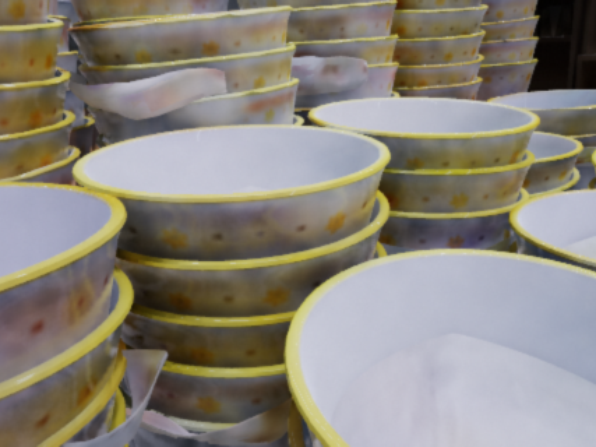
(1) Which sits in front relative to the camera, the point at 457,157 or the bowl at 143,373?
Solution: The nearer one is the bowl at 143,373.
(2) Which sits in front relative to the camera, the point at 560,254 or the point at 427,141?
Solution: The nearer one is the point at 560,254.
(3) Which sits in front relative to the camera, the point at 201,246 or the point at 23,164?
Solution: The nearer one is the point at 201,246.
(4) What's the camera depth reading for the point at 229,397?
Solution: The point at 229,397 sits about 0.183 m away.
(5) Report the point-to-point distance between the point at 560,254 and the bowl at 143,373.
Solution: It comes to 0.148 m.
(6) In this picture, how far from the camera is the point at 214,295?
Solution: Roughly 0.172 m from the viewpoint.
